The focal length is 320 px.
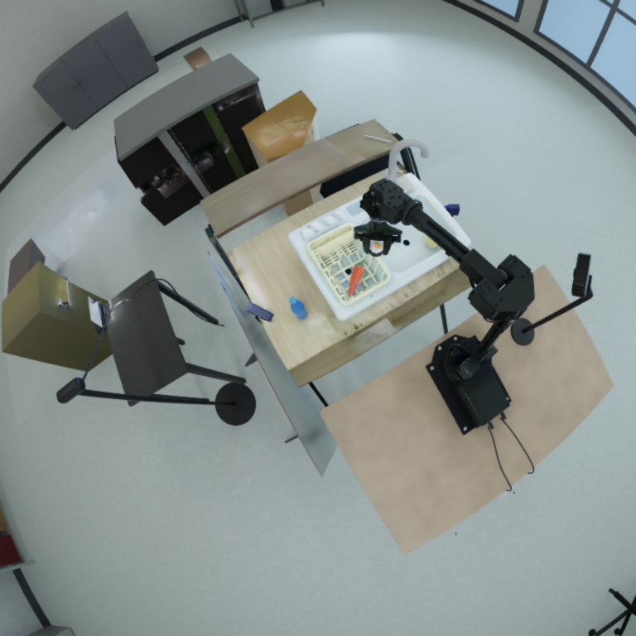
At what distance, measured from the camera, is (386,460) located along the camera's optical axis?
69.4 centimetres

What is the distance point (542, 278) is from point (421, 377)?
0.476 meters

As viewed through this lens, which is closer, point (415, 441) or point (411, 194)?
point (415, 441)

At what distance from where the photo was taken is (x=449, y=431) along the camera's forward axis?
691 mm

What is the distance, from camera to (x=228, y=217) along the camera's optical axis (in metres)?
0.809

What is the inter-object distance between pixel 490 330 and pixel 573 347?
0.493 m

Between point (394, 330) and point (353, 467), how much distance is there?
1.146 feet

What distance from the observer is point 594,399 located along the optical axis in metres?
0.643

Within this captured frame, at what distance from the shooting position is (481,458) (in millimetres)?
661

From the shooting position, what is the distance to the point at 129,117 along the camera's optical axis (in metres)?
1.264

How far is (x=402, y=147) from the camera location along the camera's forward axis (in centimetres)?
60.4

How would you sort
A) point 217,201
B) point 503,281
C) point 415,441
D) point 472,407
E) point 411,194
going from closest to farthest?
point 503,281, point 472,407, point 415,441, point 411,194, point 217,201

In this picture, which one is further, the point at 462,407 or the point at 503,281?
the point at 462,407

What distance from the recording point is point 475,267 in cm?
41.0

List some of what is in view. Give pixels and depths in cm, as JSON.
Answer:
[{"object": "gray faucet", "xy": [418, 142], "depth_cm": 59.1}, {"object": "yellow dish rack", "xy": [346, 229], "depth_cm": 75.1}]

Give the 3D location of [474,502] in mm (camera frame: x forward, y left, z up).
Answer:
(631, -393, -461)

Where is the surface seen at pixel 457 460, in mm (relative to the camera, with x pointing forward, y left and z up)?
(669, -341, -349)

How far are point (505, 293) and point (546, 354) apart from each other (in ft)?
1.661
